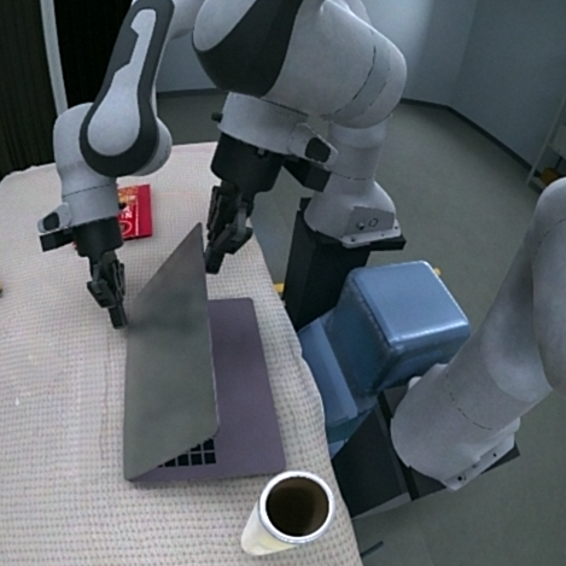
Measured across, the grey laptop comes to 21 centimeters.
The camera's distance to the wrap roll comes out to 22 centimeters.
